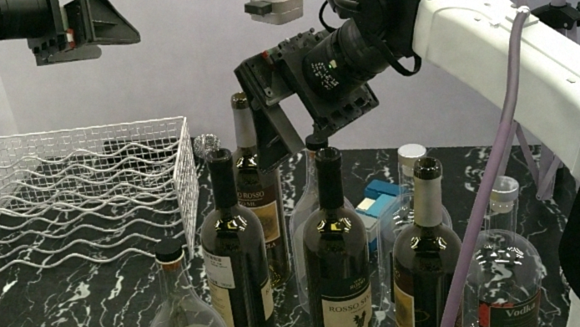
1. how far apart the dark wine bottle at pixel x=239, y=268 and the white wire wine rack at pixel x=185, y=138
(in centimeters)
41.1 cm
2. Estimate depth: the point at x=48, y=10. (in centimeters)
79.6 cm
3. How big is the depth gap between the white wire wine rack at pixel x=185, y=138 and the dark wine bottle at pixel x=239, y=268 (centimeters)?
36.0 cm
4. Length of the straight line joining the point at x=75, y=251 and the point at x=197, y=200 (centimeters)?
22.4 cm
